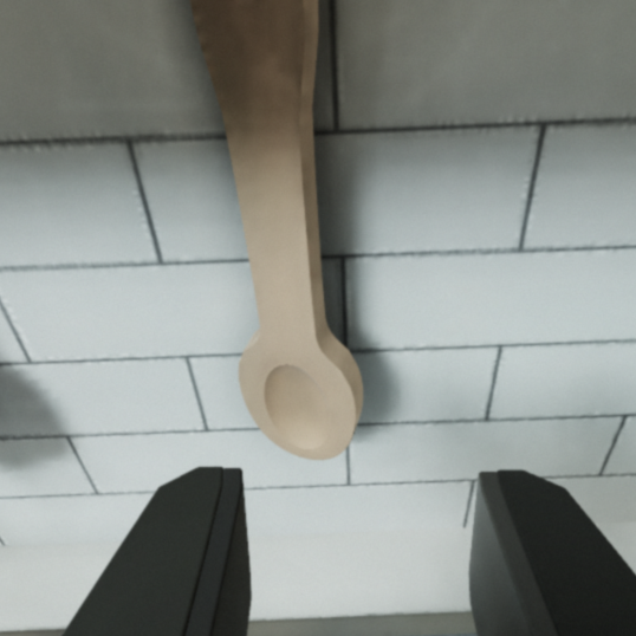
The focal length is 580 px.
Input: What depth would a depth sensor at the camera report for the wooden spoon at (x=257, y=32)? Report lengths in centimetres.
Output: ~9.8 cm.
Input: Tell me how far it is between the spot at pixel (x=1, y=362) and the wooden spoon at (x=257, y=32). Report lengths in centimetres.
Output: ~14.1 cm.
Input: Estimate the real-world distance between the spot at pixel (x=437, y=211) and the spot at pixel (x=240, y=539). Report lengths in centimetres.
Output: ~9.7 cm.
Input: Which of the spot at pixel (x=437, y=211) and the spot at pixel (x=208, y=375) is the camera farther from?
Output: The spot at pixel (x=208, y=375).
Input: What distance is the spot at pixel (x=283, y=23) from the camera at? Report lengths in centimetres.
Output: ~9.5 cm.
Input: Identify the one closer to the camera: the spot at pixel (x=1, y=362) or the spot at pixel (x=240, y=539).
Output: The spot at pixel (x=240, y=539).
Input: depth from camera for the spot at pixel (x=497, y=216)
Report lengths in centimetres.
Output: ~14.9 cm.
